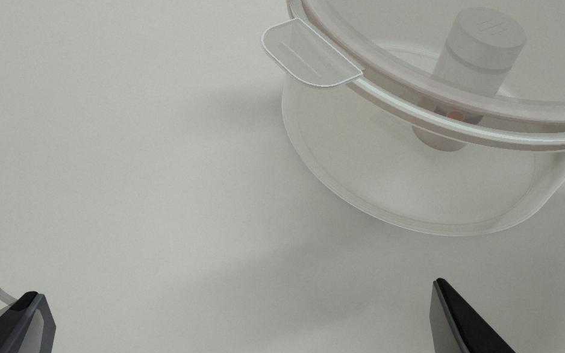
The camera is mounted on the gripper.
In this image, the depth of the spot at x=46, y=130 is roughly 0.267 metres.
The range from the camera to the spot at x=303, y=252 is 0.245 metres.
From the look of it, the spot at x=215, y=290 is 0.228 metres from the camera.
From the lens, the spot at x=495, y=342 is about 0.090 metres away.
distance from the spot at x=47, y=32 to the spot at x=303, y=252 is roughly 0.189 metres
In this image, the depth of the spot at x=132, y=306 is roughly 0.218 metres.
